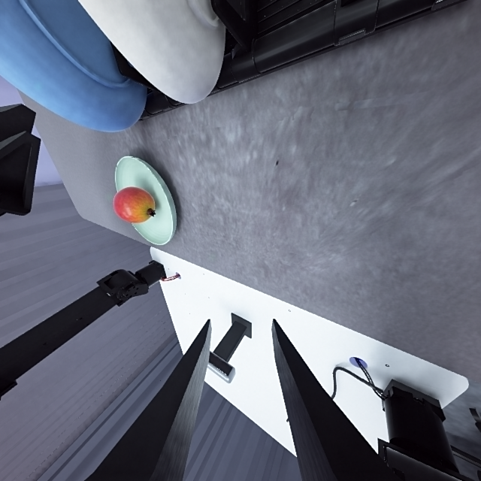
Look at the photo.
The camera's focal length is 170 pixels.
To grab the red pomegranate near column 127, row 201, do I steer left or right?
Left.

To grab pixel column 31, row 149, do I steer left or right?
Left.

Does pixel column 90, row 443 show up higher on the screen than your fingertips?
No.

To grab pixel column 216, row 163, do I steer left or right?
Left.

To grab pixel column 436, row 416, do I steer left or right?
Right.

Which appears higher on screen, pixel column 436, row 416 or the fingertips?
The fingertips.

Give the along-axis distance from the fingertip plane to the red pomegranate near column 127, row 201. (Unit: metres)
About 0.266 m.

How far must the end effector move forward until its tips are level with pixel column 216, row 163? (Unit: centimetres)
About 23.3 cm.

